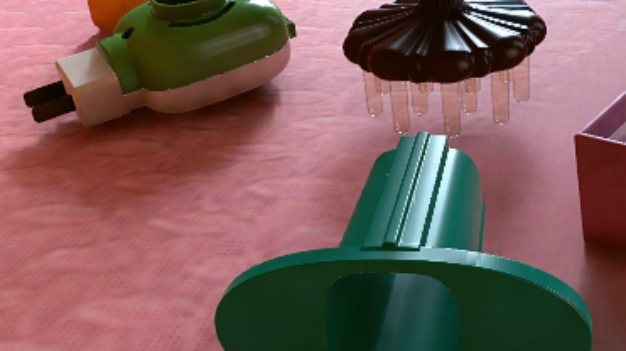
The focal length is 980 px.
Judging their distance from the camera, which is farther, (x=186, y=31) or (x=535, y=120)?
(x=186, y=31)

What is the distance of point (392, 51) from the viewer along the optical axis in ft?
0.99

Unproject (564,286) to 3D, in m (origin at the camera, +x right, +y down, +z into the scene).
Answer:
(0.049, 0.021, 0.189)

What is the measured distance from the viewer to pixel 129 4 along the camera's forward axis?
438 millimetres

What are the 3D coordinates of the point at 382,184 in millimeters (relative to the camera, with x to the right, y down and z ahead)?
(16, 2, 222)

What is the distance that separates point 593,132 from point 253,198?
0.341ft

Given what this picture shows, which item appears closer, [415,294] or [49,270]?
[415,294]

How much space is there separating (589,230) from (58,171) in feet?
0.57

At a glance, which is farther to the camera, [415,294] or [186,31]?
[186,31]

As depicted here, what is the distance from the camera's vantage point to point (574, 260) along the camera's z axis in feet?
0.80

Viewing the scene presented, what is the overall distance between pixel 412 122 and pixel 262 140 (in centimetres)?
5.1

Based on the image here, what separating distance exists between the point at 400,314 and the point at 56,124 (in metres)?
0.18

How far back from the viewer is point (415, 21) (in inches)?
12.40

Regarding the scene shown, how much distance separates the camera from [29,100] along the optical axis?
356 mm

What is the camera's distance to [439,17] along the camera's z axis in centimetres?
31.2

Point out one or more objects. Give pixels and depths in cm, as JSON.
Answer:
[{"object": "brown head massager", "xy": [382, 44], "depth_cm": 30.9}, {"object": "teal dough extruder plunger", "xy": [395, 301], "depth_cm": 23.6}]

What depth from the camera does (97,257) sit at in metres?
0.28

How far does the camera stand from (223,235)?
0.913ft
